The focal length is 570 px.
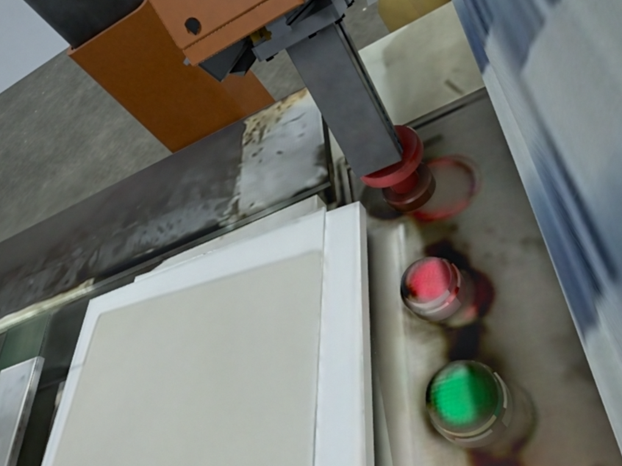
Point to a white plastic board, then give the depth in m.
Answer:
(338,419), 0.231 m

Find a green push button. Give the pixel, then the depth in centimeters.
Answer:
(470, 406), 21.6 centimeters

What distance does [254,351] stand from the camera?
27.0cm

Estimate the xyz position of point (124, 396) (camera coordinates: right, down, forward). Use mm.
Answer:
(-99, 87, 300)

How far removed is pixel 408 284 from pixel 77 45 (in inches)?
25.05

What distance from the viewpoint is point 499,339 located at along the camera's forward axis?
0.789 ft

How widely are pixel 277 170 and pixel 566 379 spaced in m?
0.231

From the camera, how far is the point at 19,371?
0.370m

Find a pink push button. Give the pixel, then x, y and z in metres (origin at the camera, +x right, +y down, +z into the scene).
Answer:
(434, 282), at (0.055, 0.022, 0.254)

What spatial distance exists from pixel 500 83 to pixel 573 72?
0.030 metres

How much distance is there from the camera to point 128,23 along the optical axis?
69.5 centimetres

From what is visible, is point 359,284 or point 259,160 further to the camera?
point 259,160

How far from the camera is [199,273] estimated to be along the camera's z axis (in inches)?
12.73

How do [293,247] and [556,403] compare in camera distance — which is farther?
[293,247]

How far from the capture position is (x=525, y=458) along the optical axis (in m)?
0.211

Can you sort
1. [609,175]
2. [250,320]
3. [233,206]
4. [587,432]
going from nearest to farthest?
[609,175], [587,432], [250,320], [233,206]

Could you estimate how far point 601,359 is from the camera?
4.20 inches

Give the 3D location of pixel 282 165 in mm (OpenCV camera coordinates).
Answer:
(-19, -46, 389)

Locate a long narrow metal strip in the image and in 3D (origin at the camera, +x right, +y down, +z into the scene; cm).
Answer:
[11,395], at (-19.1, 10.3, 36.0)

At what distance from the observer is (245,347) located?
275 millimetres

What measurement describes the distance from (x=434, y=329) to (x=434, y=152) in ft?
0.354
